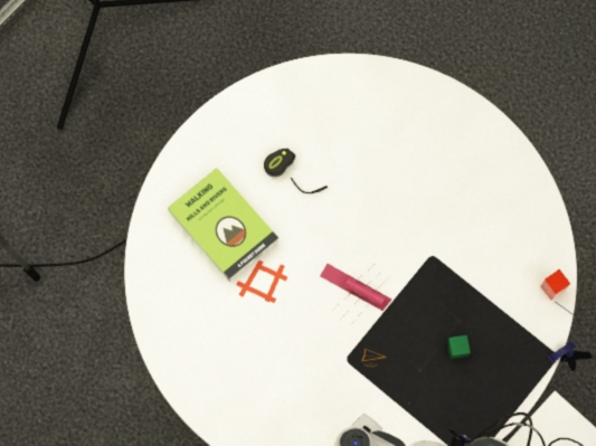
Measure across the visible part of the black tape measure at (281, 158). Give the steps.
True size ≈ 9.0 cm
Edges: (267, 173), (290, 149)
Size in pixels = √((290 - 267)² + (173 - 149)²) = 33 px
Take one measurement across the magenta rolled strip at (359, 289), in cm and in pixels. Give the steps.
True size ≈ 20.2 cm
Edges: (319, 274), (391, 301)
Size in pixels = √((391 - 319)² + (301 - 274)²) = 77 px
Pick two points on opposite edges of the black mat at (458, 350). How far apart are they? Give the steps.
True size ≈ 37.0 cm
Edges: (408, 412), (495, 305)
Size in pixels = √((495 - 408)² + (412 - 305)²) = 138 px
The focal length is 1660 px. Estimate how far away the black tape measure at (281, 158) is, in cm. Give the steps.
Depth = focal length · true size / size in pixels = 1660 · 9.0 / 33 = 452.7 cm
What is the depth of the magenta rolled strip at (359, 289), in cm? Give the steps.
Depth = focal length · true size / size in pixels = 1660 · 20.2 / 77 = 435.5 cm
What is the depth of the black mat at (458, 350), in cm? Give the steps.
Depth = focal length · true size / size in pixels = 1660 · 37.0 / 138 = 445.1 cm
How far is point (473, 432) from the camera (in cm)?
432.4
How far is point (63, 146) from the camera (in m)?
5.334
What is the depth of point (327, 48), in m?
5.405
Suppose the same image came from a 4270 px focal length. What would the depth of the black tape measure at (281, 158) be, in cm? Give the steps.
Depth = focal length · true size / size in pixels = 4270 · 9.0 / 33 = 1164.5 cm
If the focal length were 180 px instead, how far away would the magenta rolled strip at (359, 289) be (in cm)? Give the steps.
Depth = focal length · true size / size in pixels = 180 · 20.2 / 77 = 47.2 cm
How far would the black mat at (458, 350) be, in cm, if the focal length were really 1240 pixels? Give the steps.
Depth = focal length · true size / size in pixels = 1240 · 37.0 / 138 = 332.5 cm
